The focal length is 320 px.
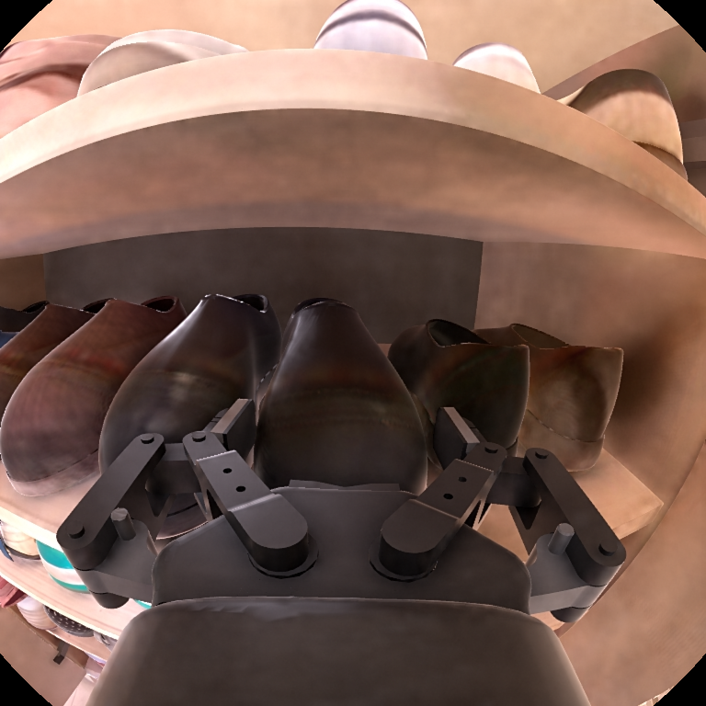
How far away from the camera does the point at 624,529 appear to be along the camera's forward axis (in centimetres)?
11.5

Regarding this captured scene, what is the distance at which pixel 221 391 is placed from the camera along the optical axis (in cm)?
14.7

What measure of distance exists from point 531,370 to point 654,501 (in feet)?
0.422

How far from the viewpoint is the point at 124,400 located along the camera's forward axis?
0.123 m

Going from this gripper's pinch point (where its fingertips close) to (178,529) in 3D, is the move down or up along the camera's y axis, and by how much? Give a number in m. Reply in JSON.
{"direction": "down", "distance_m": 0.044}

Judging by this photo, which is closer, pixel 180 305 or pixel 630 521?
pixel 630 521

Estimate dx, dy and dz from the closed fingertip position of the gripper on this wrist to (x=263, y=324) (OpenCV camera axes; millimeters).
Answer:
(-69, -55, 100)

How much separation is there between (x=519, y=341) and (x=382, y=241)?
0.232 meters

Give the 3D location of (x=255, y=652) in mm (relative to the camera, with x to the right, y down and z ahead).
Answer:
(-8, 25, 18)

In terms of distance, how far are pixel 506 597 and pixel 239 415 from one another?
0.111m

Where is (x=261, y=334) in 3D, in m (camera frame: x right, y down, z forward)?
(-0.072, -0.015, 0.245)

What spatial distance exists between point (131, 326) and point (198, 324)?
77 millimetres

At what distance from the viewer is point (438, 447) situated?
5.45 inches

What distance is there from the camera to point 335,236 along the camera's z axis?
1.238 feet

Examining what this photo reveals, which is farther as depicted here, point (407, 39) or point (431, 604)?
point (407, 39)

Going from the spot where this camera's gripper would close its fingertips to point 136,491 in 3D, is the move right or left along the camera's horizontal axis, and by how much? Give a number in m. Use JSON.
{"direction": "left", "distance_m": 0.058}

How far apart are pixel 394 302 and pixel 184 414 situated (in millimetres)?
326

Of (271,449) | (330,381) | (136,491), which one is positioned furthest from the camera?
(330,381)

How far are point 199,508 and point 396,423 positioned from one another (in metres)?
0.094

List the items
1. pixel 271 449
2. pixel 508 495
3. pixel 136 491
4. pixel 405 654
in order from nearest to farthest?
1. pixel 405 654
2. pixel 136 491
3. pixel 508 495
4. pixel 271 449

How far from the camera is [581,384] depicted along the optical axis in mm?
149

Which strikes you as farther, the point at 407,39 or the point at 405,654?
the point at 407,39

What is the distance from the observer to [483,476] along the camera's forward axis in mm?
77

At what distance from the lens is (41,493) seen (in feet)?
0.345

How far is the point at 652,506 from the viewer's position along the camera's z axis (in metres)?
0.117

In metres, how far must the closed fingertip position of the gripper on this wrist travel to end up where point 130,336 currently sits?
0.173

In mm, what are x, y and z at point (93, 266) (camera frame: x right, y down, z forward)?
(-386, -129, 352)
